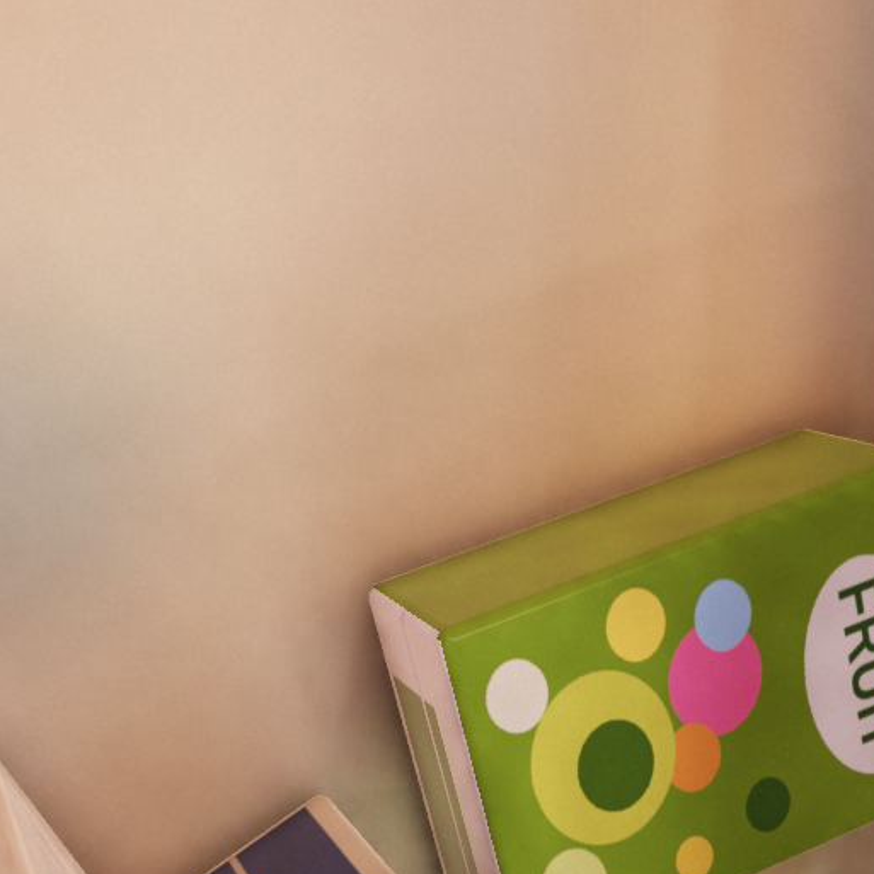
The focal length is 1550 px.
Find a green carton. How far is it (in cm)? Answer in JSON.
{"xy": [806, 571], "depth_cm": 26.0}
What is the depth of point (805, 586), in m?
0.260
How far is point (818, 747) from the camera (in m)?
0.269
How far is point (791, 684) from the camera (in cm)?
26.4
